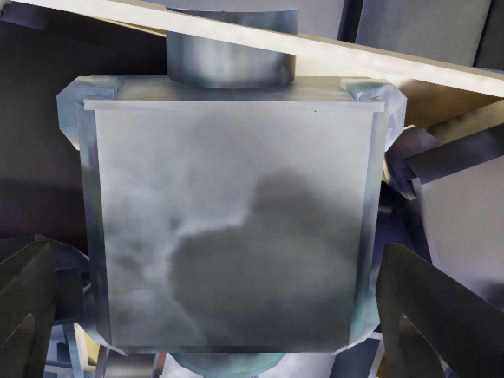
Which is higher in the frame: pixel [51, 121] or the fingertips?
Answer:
In the frame, pixel [51, 121] appears higher than the fingertips.
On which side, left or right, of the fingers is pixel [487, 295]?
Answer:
Right, I think.
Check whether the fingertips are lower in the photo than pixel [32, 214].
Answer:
Yes.
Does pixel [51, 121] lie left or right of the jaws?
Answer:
Left!
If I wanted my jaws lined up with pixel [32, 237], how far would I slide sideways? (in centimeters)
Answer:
4 cm to the left, more or less.
